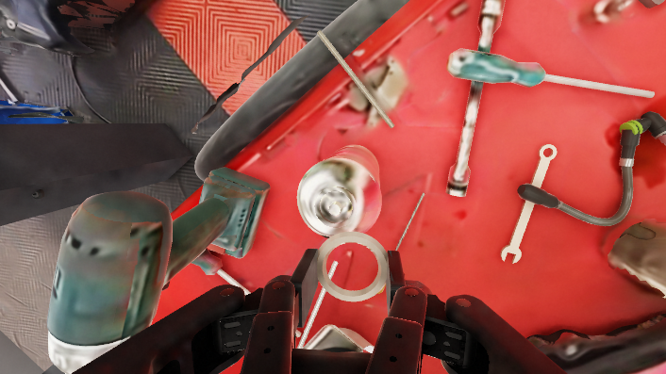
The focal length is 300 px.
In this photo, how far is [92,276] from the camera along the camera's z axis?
185 millimetres

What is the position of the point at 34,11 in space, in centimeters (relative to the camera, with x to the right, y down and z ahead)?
(-72.8, -43.8, 78.9)

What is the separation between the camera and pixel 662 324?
330 millimetres

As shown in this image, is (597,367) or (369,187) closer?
(369,187)

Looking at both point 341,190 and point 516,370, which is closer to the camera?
point 516,370

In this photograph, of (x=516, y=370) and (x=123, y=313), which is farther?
(x=123, y=313)

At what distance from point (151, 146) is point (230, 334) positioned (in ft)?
2.94

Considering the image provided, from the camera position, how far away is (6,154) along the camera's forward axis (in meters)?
0.56

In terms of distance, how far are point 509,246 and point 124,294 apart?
1.255ft

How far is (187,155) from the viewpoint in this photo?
3.188ft

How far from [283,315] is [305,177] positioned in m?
0.14

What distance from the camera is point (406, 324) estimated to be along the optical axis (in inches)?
3.56

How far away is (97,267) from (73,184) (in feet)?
1.99

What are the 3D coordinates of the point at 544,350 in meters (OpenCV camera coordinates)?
(0.268, 0.204, 0.350)

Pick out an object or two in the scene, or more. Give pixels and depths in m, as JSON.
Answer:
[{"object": "silver can", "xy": [341, 176], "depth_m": 0.210}, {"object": "green cordless drill", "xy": [114, 282], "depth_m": 0.190}, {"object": "off-white ring", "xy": [345, 235], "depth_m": 0.156}]

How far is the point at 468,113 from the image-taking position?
1.029 feet

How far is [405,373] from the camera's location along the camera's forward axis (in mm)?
73

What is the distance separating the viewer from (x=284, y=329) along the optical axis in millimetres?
91
